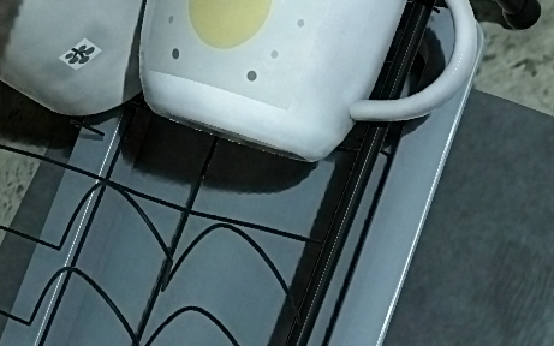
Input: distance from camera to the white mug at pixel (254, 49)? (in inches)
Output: around 20.1 inches
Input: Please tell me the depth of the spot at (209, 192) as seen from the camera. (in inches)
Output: around 25.5 inches
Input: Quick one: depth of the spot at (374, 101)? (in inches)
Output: around 21.2 inches
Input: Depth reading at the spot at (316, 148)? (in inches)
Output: around 21.3 inches
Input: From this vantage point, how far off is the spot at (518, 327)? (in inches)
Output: around 23.2 inches
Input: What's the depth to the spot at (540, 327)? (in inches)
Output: around 23.0 inches
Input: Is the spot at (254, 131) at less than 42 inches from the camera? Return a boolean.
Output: true
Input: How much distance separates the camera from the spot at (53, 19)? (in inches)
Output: around 22.8 inches
